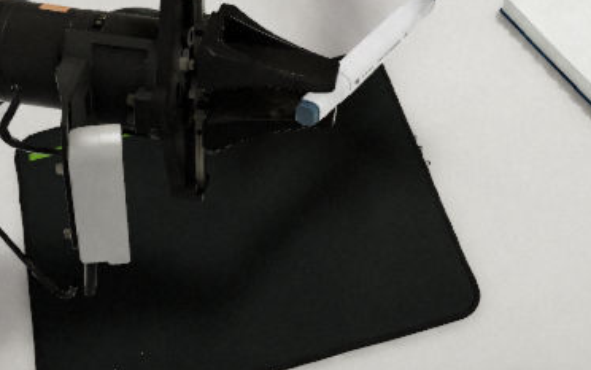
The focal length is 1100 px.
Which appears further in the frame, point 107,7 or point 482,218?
point 107,7

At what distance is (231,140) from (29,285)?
20.8cm

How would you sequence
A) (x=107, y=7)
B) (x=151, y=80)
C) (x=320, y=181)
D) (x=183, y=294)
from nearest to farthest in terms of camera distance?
(x=151, y=80), (x=183, y=294), (x=320, y=181), (x=107, y=7)

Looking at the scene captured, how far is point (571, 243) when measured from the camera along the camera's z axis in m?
0.704

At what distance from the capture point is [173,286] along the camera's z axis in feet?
2.342

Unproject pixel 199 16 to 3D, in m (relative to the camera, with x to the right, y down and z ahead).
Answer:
(-0.050, -0.088, 0.579)

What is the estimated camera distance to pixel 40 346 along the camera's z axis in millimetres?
697

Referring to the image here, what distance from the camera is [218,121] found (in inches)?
23.29

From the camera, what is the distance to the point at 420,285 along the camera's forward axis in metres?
0.693

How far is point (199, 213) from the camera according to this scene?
75.0 cm

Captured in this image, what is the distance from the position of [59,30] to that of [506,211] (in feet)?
1.035

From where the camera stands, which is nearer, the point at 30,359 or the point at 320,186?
the point at 30,359

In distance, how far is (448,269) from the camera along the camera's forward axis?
2.290 feet

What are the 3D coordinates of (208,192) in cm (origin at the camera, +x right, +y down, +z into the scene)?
(-6.0, 0.5, 76.0)

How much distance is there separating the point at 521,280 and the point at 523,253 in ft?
0.069

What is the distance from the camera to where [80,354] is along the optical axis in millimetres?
689

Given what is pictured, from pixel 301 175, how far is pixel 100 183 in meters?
0.236

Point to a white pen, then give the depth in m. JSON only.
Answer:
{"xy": [396, 21], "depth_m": 0.645}
